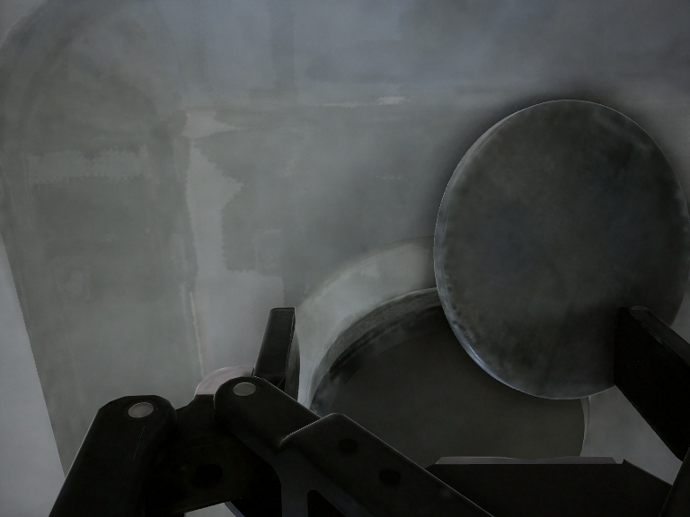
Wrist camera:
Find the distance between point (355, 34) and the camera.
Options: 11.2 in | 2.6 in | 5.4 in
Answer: 5.4 in
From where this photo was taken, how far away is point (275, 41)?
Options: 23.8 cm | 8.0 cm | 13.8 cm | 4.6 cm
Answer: 13.8 cm
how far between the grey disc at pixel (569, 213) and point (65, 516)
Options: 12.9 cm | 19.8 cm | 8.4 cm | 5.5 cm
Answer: 12.9 cm
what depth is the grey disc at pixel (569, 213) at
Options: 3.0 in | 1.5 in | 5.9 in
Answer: 5.9 in
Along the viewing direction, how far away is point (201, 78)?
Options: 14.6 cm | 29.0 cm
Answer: 14.6 cm
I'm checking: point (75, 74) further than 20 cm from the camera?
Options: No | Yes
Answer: No
